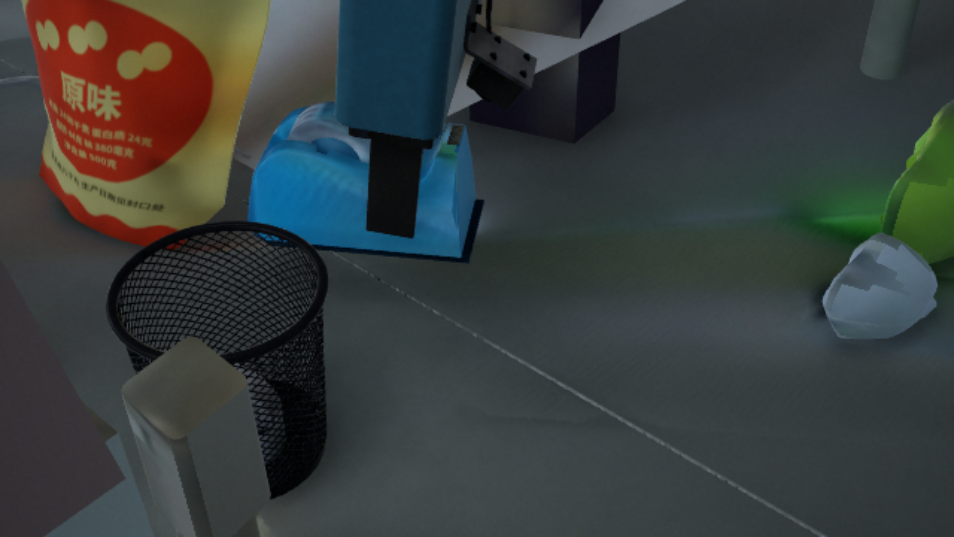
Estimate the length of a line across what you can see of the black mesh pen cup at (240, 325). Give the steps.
True span: about 10.4 cm
Edge pixels: (152, 242), (326, 405)
Span in pixels = sqrt((326 - 152)^2 + (405 - 242)^2) = 238 px
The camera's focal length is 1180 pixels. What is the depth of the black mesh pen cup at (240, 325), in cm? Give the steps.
Depth = focal length * true span / span in pixels = 1180 * 10.4 / 238 = 51.6 cm
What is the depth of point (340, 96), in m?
0.488
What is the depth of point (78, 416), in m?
0.339
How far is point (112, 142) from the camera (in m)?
0.639
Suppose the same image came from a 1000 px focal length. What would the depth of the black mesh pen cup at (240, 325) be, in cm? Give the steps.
Depth = focal length * true span / span in pixels = 1000 * 10.4 / 238 = 43.7 cm
